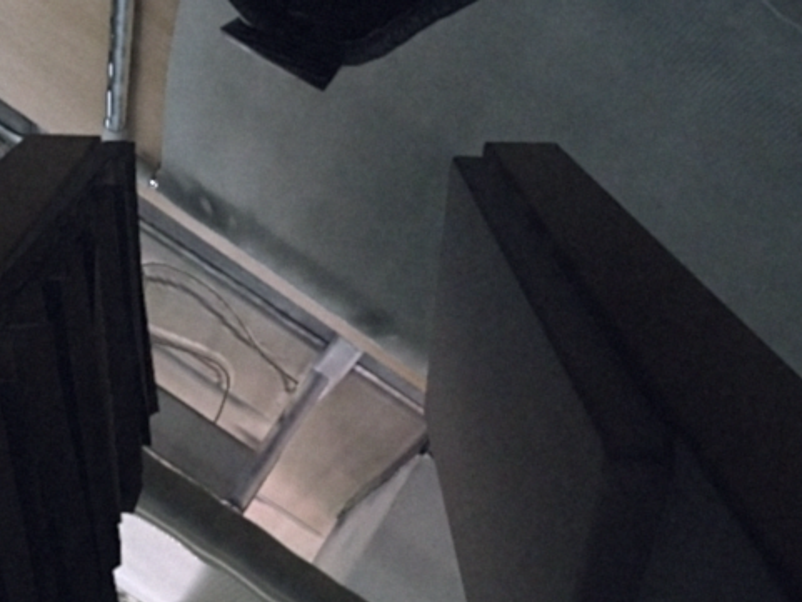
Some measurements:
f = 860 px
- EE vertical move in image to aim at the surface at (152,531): down
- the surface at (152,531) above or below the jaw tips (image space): below
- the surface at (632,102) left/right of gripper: right
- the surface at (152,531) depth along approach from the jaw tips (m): 0.07
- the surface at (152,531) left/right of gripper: left
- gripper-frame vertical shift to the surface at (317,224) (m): down by 0.11
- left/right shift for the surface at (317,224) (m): right by 0.01
